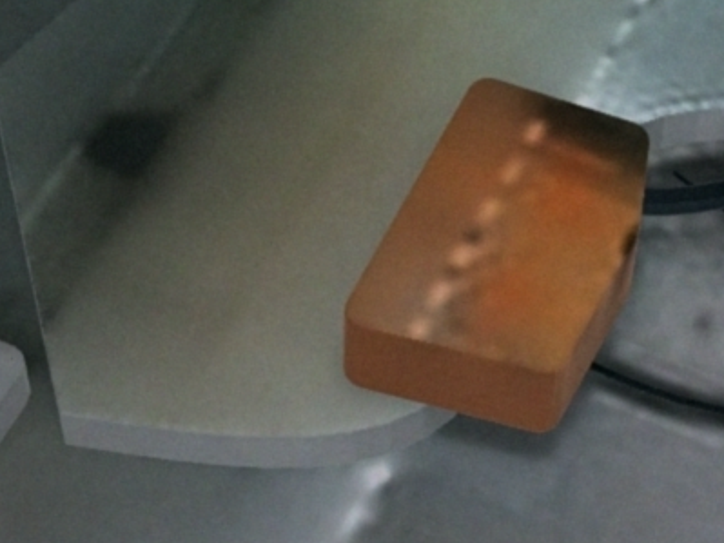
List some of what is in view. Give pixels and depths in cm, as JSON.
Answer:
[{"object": "orange block", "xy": [429, 304], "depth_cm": 89.7}]

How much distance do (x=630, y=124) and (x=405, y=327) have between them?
0.12 m

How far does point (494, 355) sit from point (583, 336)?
0.03 meters

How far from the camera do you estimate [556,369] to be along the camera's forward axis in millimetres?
884

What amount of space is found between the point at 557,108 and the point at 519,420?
11.6cm

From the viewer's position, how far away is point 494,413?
2.986 ft

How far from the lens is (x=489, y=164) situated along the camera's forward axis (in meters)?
0.93

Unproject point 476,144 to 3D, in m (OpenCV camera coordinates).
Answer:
(0.040, -0.044, 0.937)

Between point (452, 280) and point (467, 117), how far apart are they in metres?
0.07

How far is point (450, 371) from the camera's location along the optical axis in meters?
0.90

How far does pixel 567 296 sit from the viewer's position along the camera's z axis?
899 millimetres

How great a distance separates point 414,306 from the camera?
2.940ft

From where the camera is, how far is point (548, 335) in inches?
35.04

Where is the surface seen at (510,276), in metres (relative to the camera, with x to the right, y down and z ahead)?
(0.050, 0.002, 0.904)

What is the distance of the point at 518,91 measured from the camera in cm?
95.2
